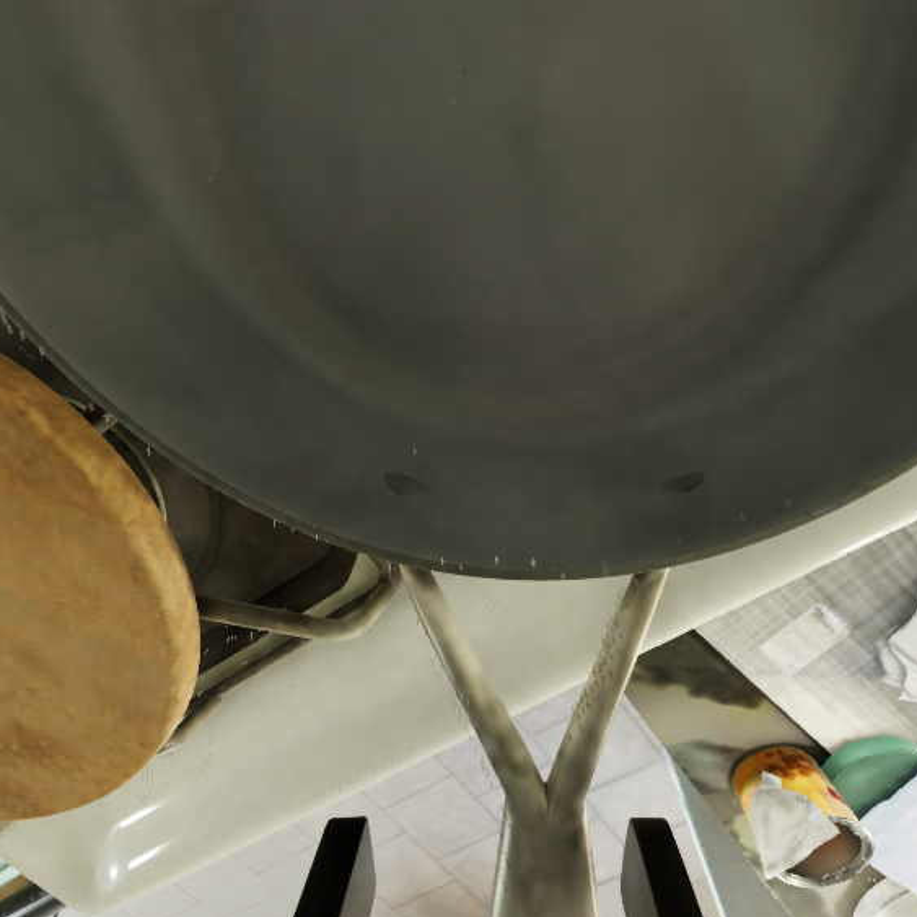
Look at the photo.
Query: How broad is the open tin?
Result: about 81 mm
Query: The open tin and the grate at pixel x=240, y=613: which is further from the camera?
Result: the open tin
